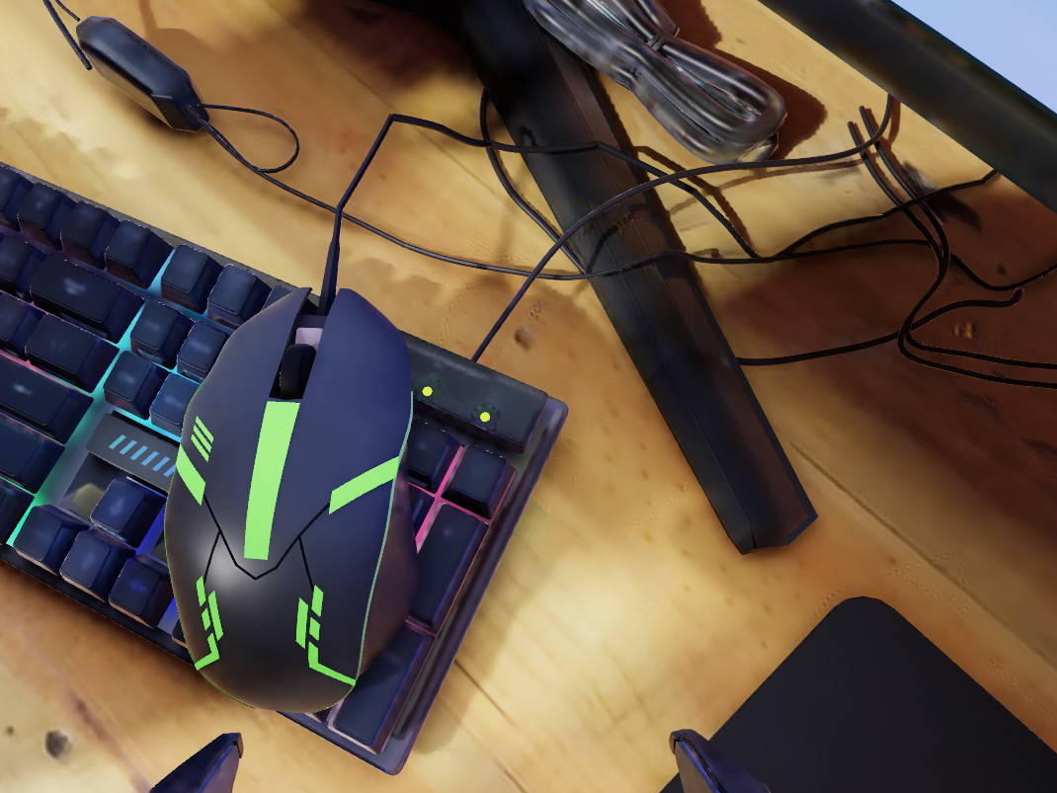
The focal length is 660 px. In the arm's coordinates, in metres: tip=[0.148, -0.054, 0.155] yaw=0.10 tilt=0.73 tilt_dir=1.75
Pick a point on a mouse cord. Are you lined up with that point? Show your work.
Mouse cord: pixel (333, 258)
Where the gripper would land if lowered straight down: (473, 696)
Offset right in the image ≈ -0.040 m
Offset up in the image ≈ 0.133 m
Image right, in the arm's axes = (cos(yaw), sin(yaw)) = (cos(0.10), sin(0.10)) = (0.995, 0.100)
Image up, in the arm's axes = (-sin(yaw), cos(yaw)) = (-0.100, 0.995)
Move = offset right × image right + offset up × image up = -0.040 × (0.995, 0.100) + 0.133 × (-0.100, 0.995) = (-0.053, 0.128) m
New position = tip + move = (0.148, -0.054) + (-0.053, 0.128) = (0.095, 0.074) m
Distance to move = √((-0.053)² + 0.128²) = 0.139 m
Lined up (within 0.02 m)? 0.139 ≥ 0.02, so no
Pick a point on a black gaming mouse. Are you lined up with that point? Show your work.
Black gaming mouse: pixel (326, 442)
Where the gripper would land if lowered straight down: (473, 696)
Offset right in the image ≈ -0.034 m
Offset up in the image ≈ 0.067 m
Image right, in the arm's axes = (cos(yaw), sin(yaw)) = (cos(0.10), sin(0.10)) = (0.995, 0.100)
Image up, in the arm's axes = (-sin(yaw), cos(yaw)) = (-0.100, 0.995)
Move = offset right × image right + offset up × image up = -0.034 × (0.995, 0.100) + 0.067 × (-0.100, 0.995) = (-0.041, 0.063) m
New position = tip + move = (0.148, -0.054) + (-0.041, 0.063) = (0.107, 0.009) m
Distance to move = √((-0.041)² + 0.063²) = 0.075 m
Lined up (within 0.02 m)? 0.075 ≥ 0.02, so no
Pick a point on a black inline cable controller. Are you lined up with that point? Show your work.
Black inline cable controller: pixel (94, 39)
Where the gripper would land if lowered straight down: (473, 696)
Offset right in the image ≈ -0.150 m
Offset up in the image ≈ 0.254 m
Image right, in the arm's axes = (cos(yaw), sin(yaw)) = (cos(0.10), sin(0.10)) = (0.995, 0.100)
Image up, in the arm's axes = (-sin(yaw), cos(yaw)) = (-0.100, 0.995)
Move = offset right × image right + offset up × image up = -0.150 × (0.995, 0.100) + 0.254 × (-0.100, 0.995) = (-0.175, 0.238) m
New position = tip + move = (0.148, -0.054) + (-0.175, 0.238) = (-0.027, 0.184) m
Distance to move = √((-0.175)² + 0.238²) = 0.295 m
Lined up (within 0.02 m)? 0.295 ≥ 0.02, so no
